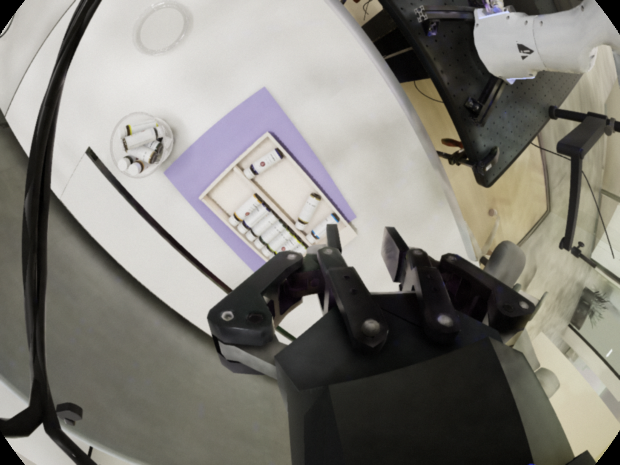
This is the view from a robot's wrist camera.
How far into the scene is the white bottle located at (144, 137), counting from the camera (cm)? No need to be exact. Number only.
35
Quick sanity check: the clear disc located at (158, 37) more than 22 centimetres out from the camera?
yes
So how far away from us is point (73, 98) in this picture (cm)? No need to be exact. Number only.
32
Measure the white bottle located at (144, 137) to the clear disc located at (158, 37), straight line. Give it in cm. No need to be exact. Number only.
21
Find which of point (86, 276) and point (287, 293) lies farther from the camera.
point (86, 276)
